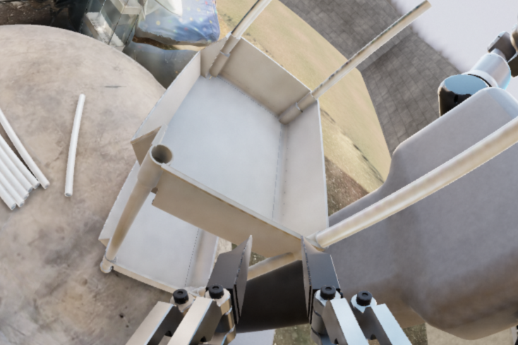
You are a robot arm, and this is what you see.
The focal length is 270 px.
Q1. Hey, is the hand aimed at the spot at [154, 148] to within about 5 cm?
[A] No
[B] Yes
A1. A

Q2. does the spot at [456, 164] fall within 9 cm of gripper tips
[A] Yes
[B] No
A2. B

Q3. How far ahead of the fingertips, along the gripper's axis, is the upright rod at [133, 200]?
[A] 2.4 cm
[B] 1.4 cm
[C] 4.1 cm
A3. C

Q4. Operator question: is the upright rod at [133, 200] to the gripper's left in this view?
[A] Yes
[B] No
A4. A

Q5. how far in front of the tool tip is the white tray at [269, 166], along the approach
[A] 20.0 cm
[B] 34.4 cm
A5. A

Q6. How far away along the pointing direction is the spot at [154, 148] from the gripper fingertips?
[A] 3.9 cm
[B] 2.5 cm
A6. B

Q7. How far above or below the gripper's pointing line is the upright rod at [133, 200] in the wrist camera image in centimeters?
A7. up: 0.9 cm

Q8. Would you need to slide right to line up with the white tray at [269, 166]?
[A] No
[B] Yes
A8. A

